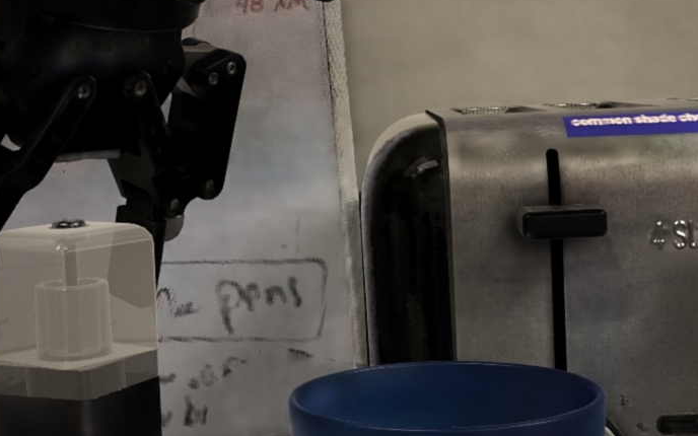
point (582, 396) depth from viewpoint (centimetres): 40.1
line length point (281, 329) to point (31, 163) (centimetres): 33.6
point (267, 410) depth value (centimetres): 80.7
